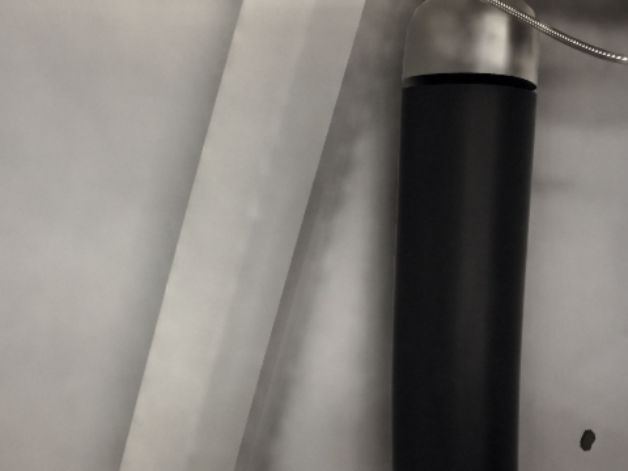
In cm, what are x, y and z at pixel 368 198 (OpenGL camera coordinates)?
(1.1, 0.8, -20.1)

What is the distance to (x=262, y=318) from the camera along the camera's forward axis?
0.183m

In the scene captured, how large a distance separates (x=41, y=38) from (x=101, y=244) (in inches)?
1.85

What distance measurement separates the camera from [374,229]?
0.661ft

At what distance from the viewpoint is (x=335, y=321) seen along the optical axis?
0.672 feet

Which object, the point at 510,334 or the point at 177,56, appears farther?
the point at 177,56

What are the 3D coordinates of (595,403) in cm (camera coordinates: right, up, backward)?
(5.9, -3.5, -20.1)

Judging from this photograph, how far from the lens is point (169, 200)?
21.0cm

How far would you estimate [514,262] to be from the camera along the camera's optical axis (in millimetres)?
179

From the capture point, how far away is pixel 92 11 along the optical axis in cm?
20.7

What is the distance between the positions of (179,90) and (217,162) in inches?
1.45

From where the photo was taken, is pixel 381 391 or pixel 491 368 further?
pixel 381 391

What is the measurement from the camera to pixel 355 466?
0.684 feet

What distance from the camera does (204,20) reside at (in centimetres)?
20.5

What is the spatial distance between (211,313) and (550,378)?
74 millimetres

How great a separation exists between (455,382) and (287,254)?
4.0cm

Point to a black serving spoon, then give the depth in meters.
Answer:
(441, 425), 0.177 meters
